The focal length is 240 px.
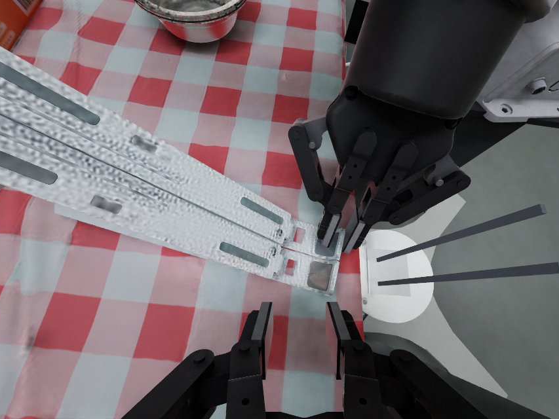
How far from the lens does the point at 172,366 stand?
194mm

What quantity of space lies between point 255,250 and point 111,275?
0.13 meters

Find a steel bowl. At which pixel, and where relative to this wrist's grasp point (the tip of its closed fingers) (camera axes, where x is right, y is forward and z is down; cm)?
[224,27], offset (-7.8, 14.5, -28.9)

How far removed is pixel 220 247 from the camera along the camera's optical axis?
0.18 m

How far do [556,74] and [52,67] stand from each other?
57.2 cm

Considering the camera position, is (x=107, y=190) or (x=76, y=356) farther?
(x=76, y=356)

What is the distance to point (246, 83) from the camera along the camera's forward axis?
0.956ft

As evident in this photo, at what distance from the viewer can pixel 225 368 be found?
10.4 centimetres

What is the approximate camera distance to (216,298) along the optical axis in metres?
0.21

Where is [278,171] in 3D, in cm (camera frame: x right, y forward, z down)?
(0.0, 25.2, -4.1)

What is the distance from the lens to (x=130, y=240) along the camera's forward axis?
22.6 cm

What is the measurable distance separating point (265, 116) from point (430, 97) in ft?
0.64

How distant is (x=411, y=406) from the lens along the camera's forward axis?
9.5cm

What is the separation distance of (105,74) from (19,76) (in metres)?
0.20

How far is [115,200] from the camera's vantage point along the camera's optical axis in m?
0.15

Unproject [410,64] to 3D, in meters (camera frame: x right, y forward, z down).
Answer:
(0.062, 0.107, -0.068)

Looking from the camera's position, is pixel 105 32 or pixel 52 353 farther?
pixel 105 32

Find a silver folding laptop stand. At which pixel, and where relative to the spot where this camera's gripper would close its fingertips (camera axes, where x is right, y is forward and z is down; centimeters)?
(211, 222), offset (-6.2, 3.1, -5.9)

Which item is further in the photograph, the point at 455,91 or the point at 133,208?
the point at 133,208
